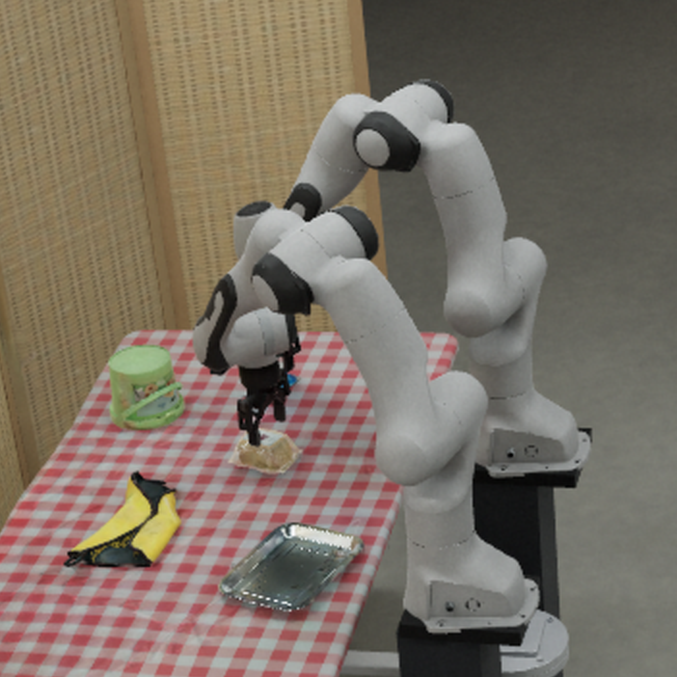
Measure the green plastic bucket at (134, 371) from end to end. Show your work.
Real span ≈ 12.7 cm
Opposite edges: (110, 385), (175, 379)
Span in pixels = √((175 - 110)² + (385 - 379)²) = 65 px
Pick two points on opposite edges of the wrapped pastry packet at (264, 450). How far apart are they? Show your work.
Real span ≈ 11.9 cm
Opposite edges: (237, 443), (298, 459)
Span in pixels = √((298 - 237)² + (459 - 443)²) = 63 px
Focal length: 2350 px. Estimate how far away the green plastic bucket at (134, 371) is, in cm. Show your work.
Distance = focal length × real span / span in pixels = 2350 × 12.7 / 65 = 459.2 cm
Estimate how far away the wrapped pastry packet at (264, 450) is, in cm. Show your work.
Distance = focal length × real span / span in pixels = 2350 × 11.9 / 63 = 443.9 cm
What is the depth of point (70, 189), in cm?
512.7
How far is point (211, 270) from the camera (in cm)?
542.1
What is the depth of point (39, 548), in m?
4.279
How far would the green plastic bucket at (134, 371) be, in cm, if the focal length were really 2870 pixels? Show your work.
Distance = focal length × real span / span in pixels = 2870 × 12.7 / 65 = 560.8 cm
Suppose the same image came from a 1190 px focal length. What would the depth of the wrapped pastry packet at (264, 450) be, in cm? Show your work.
Distance = focal length × real span / span in pixels = 1190 × 11.9 / 63 = 224.8 cm
